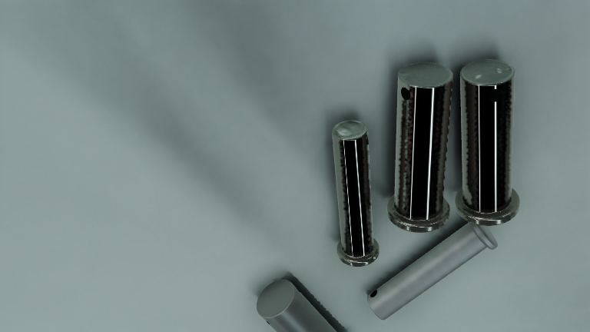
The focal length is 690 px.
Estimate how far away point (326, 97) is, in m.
0.255
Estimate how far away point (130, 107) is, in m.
0.238
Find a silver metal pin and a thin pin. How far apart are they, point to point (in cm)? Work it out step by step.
Silver metal pin: pixel (489, 88), depth: about 24.6 cm
Thin pin: pixel (432, 273), depth: about 30.7 cm
Difference across the image: about 7.6 cm
Depth difference = 30.7 - 24.6 = 6.1 cm
Total distance = sqrt(difference across the image^2 + depth difference^2) = sqrt(7.6^2 + 6.1^2) = 9.7 cm
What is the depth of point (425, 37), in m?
0.250
